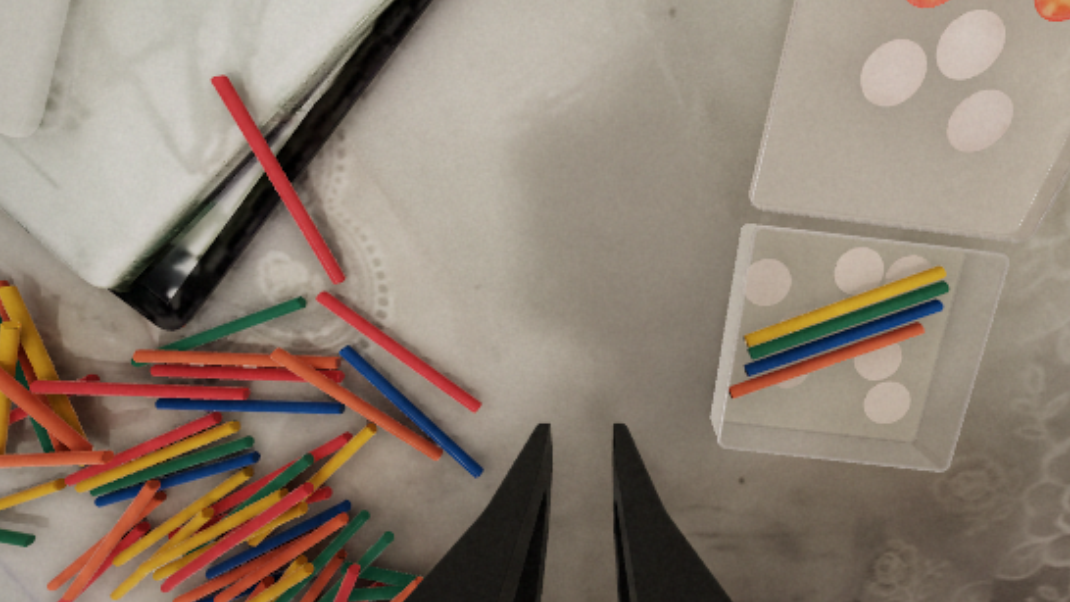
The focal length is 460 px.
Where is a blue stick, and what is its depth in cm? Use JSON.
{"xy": [291, 534], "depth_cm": 19.7}
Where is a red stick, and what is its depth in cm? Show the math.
Position in the image: (389, 342)
Edge pixels: (319, 294), (478, 408)
Size in pixels = sqrt((478 - 319)^2 + (408 - 294)^2) = 196 px
True size ≈ 7.4 cm
Depth = focal length * true size / size in pixels = 460 * 7.4 / 196 = 17.4 cm
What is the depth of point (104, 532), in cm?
20.4
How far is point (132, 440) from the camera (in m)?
0.194
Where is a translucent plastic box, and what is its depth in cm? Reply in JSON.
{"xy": [951, 38], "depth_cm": 13.4}
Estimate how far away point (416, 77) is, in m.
0.162
